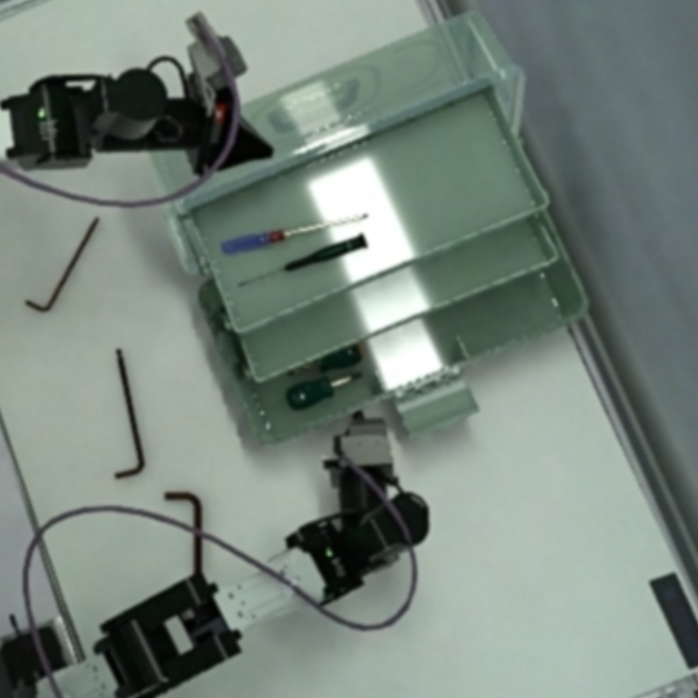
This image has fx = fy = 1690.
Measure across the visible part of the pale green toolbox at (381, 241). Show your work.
Actual size ≈ 45.5 cm
Endpoints: (313, 74), (456, 423)
Apparent size = √((456 - 313)² + (423 - 74)²) = 377 px
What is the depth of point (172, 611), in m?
1.699
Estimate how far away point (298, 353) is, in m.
1.999
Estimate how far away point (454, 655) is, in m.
2.036
